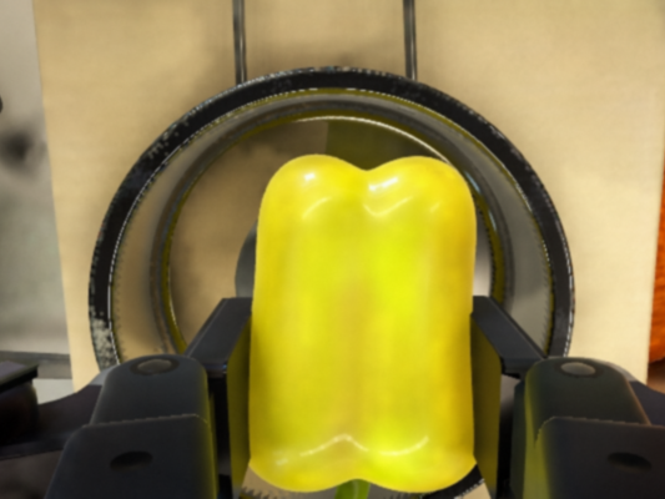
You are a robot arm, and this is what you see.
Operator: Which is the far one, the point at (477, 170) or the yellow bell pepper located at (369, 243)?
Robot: The point at (477, 170), it's more distant.
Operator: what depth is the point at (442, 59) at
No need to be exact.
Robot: Close to 15 centimetres.
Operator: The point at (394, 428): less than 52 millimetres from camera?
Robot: no
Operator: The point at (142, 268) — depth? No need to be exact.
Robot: It's 15 centimetres away.
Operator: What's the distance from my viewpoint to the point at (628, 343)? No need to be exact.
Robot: It's roughly 17 centimetres from the lens.
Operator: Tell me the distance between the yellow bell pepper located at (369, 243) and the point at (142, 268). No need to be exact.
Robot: Around 7 centimetres.
